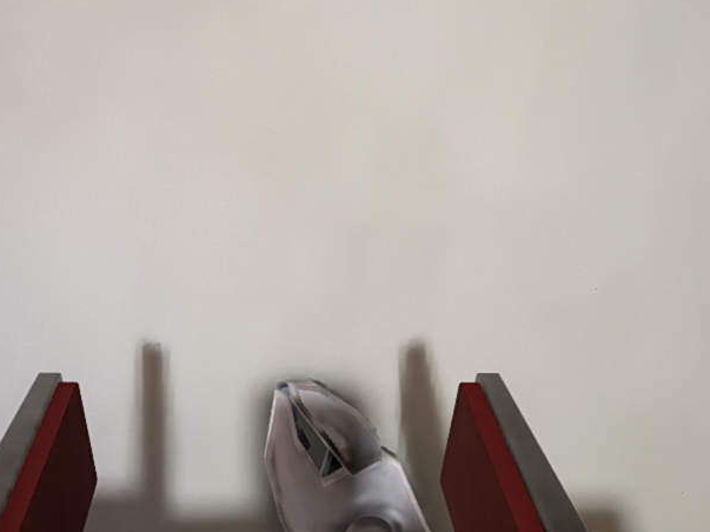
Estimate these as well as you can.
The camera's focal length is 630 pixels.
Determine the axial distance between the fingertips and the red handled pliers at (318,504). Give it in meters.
About 0.035 meters along the axis.

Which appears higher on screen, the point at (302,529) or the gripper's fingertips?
In the 2D image, the gripper's fingertips appear higher than the point at (302,529).

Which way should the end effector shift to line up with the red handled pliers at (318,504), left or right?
Should be right.

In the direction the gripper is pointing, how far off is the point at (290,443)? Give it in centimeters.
Estimated 4.2 centimeters.

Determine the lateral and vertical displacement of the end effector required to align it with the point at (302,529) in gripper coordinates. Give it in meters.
The in-plane displacement from the gripper axis to the point at (302,529) amounts to 0.009 meters to the right and 0.068 meters down.

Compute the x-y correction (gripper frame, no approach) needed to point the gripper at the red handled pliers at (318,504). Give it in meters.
Move the gripper 0.013 meters to the right and 0.063 meters down.

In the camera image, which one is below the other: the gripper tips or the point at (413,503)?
In the camera image, the point at (413,503) is below the gripper tips.

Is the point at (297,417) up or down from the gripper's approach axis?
To aim directly at the point at (297,417), the end effector must shift, in its own frame, down.

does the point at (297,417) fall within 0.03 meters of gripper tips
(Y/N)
N

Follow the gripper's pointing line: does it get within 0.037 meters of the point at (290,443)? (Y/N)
N

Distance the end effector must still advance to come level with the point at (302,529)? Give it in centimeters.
The point at (302,529) is 3.1 centimeters ahead.

